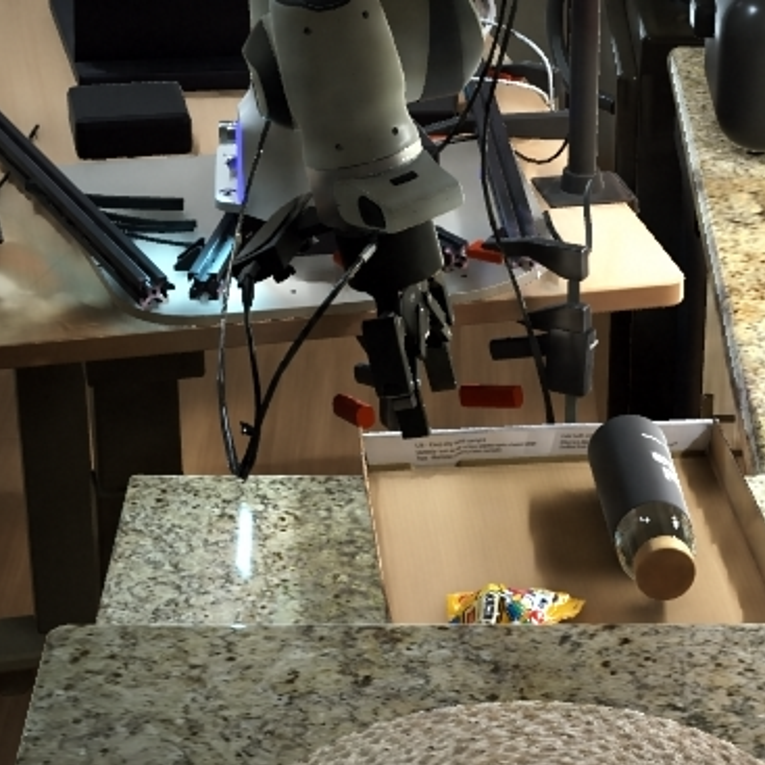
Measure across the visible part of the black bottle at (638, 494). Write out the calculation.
Actual span ~ 6.8 cm
Edges: (602, 505), (679, 482)
Span in pixels = sqrt((679 - 602)**2 + (505 - 482)**2) = 80 px
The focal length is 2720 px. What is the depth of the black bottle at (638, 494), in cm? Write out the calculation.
Depth = focal length * actual span / span in pixels = 2720 * 6.8 / 80 = 231.2 cm
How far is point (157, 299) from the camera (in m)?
2.47
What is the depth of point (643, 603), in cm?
223.5
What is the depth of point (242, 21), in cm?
302.6
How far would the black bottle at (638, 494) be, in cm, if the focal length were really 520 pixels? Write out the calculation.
Depth = focal length * actual span / span in pixels = 520 * 6.8 / 80 = 44.2 cm
